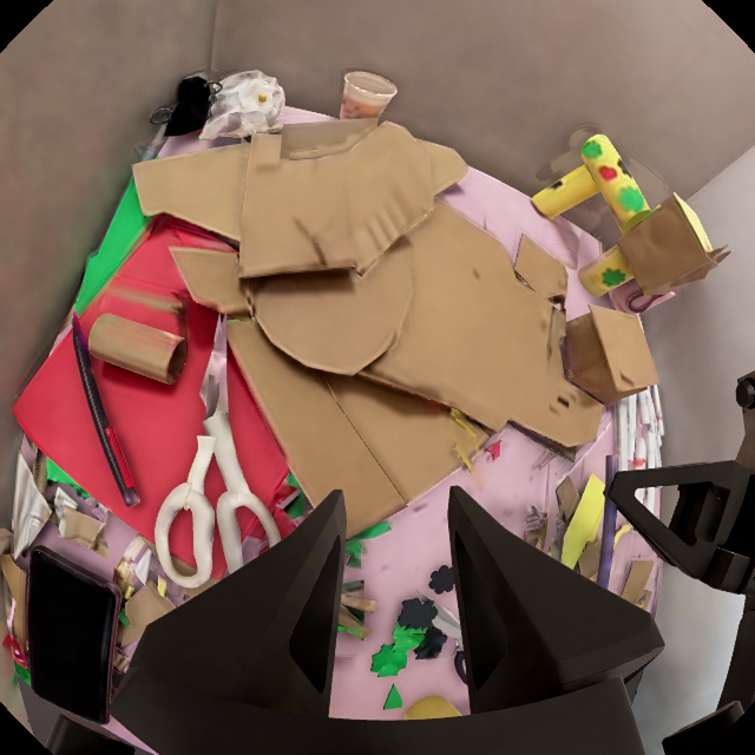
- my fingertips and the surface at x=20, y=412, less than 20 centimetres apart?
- No.
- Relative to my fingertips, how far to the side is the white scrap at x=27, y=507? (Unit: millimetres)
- Left by 273 millimetres.
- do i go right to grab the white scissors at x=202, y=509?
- No.
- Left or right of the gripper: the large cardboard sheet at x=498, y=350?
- Right.
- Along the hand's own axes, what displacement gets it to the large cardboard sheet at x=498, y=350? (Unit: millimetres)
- Right by 108 millimetres, then down by 26 millimetres, then forward by 232 millimetres.
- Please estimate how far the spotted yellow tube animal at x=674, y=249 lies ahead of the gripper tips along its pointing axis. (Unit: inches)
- Roughly 9.6 inches.
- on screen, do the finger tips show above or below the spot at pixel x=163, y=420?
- Below.
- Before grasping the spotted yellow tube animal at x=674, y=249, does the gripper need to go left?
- No.
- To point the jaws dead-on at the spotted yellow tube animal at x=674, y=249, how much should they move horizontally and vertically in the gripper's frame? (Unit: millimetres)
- Right by 339 millimetres, then up by 109 millimetres.
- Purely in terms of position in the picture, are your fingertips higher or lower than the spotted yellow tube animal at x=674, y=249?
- Lower.
